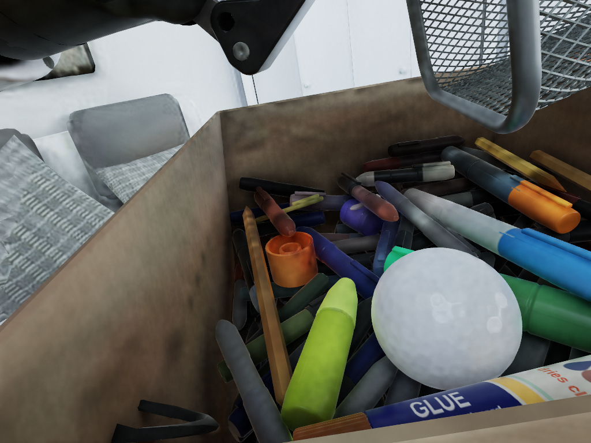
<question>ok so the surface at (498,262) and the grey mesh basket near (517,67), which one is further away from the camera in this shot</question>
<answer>surface at (498,262)</answer>
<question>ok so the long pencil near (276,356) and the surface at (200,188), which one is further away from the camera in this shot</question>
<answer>surface at (200,188)</answer>
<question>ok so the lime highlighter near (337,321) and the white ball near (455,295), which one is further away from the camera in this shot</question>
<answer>lime highlighter</answer>
